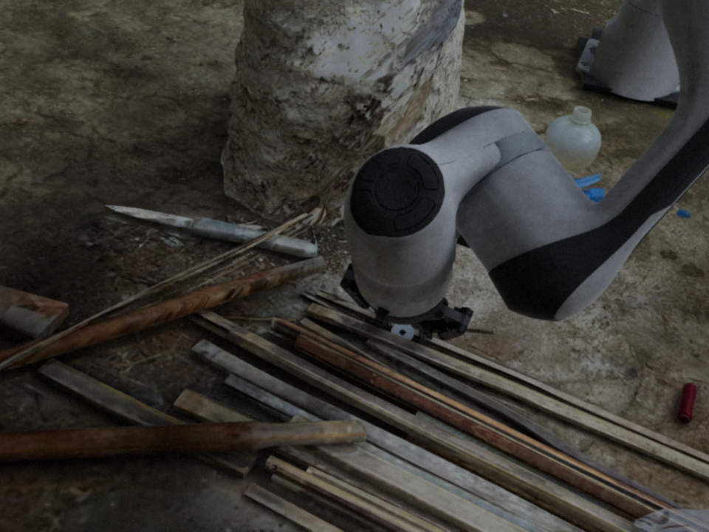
**How much distance lies between the wooden pole seen at [247, 282] and the wooden slat seen at [294, 477], point to point? Give it in centimetres. Roughly is fine.**
24

**Work out how far the spot at pixel [159, 213] is from the camera's viewpoint. Give it in centimetres. Roughly is fine.**
107

**I need to know: is the wooden slat seen at [294, 477] over 150 centimeters from the camera? Yes or no?**
No.

**Which one is more distant from the lens: the spot at pixel [201, 281] or the spot at pixel [509, 103]?**
spot at pixel [509, 103]

**I need to know which of the spot at pixel [507, 110] and the wooden pole seen at [247, 282] is farther from the camera.**
wooden pole seen at [247, 282]

**The spot at pixel [309, 233] — depth? Give it in centimetres. Roughly is fine.**
111

